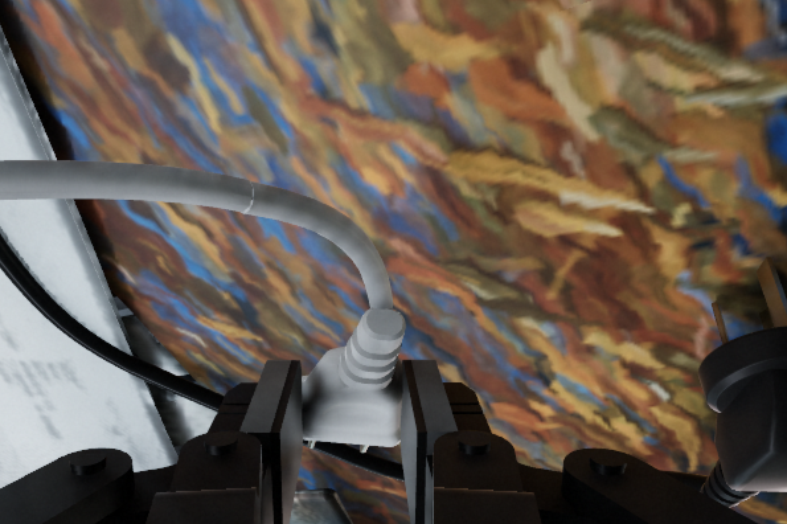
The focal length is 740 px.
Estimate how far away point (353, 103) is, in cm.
17.0
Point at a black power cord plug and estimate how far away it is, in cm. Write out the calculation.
Position in the image: (749, 380)
Edges: (779, 280), (782, 492)
Size in pixels = √((782 - 779)² + (492 - 280)²) = 212 px
True size ≈ 5.0 cm
Distance from the camera = focal length · true size / size in pixels = 740 · 5.0 / 212 = 17.5 cm
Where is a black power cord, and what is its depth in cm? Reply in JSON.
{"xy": [119, 360], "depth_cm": 24.1}
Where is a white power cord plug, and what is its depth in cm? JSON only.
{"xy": [352, 398], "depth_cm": 14.5}
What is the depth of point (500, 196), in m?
0.181
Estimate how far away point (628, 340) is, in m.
0.209
